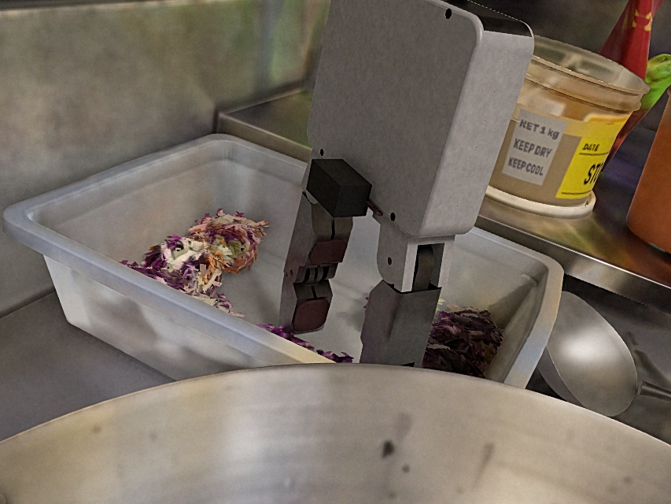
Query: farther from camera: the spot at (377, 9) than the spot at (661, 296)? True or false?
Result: false
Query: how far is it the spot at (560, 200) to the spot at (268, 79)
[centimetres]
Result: 37.4 centimeters
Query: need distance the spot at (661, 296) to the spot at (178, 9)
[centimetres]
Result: 51.8 centimeters
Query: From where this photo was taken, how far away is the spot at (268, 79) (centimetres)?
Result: 79.3 centimeters
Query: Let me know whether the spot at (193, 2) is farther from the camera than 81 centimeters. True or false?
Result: false
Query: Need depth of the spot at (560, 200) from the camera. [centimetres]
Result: 66.6 centimeters
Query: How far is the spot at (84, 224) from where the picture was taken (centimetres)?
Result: 56.2 centimeters
